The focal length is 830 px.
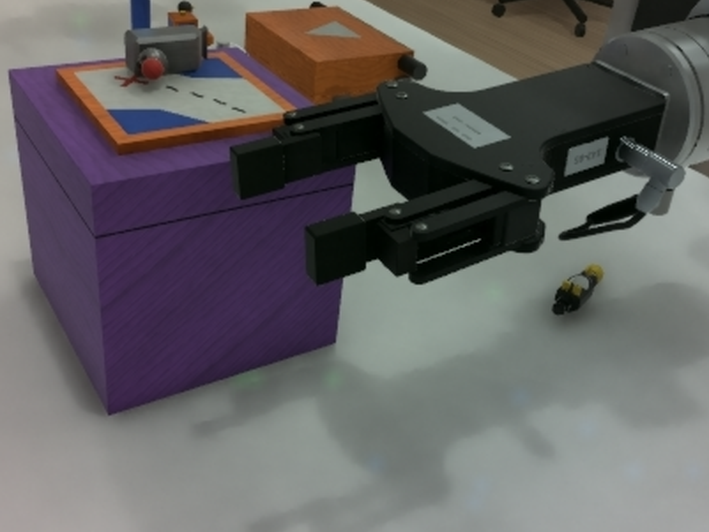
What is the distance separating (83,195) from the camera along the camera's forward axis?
0.982ft

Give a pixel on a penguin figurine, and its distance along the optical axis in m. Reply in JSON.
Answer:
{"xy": [571, 301], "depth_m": 0.440}

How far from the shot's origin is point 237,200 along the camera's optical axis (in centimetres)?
32.6

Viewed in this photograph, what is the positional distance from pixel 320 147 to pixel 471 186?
0.060 m

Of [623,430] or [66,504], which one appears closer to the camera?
[66,504]

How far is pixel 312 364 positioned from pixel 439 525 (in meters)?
0.103

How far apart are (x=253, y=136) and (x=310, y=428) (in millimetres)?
126

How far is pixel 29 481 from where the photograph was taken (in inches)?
12.48

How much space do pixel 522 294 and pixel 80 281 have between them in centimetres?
23.8

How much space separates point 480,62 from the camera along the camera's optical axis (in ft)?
2.554

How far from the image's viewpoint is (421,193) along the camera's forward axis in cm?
27.4

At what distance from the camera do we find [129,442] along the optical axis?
0.338 metres

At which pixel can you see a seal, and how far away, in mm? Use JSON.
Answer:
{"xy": [191, 43], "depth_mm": 362}

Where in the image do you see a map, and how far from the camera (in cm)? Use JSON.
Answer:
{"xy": [220, 96], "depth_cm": 35.2}

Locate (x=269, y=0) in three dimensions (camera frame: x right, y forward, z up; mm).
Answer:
(-90, 877, 283)

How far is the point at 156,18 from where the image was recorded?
0.790 m

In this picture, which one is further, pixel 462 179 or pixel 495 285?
pixel 495 285

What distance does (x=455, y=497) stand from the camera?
33.2 cm

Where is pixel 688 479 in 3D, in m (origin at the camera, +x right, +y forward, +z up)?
(0.142, 0.353, -0.091)

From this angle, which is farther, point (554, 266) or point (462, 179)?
point (554, 266)
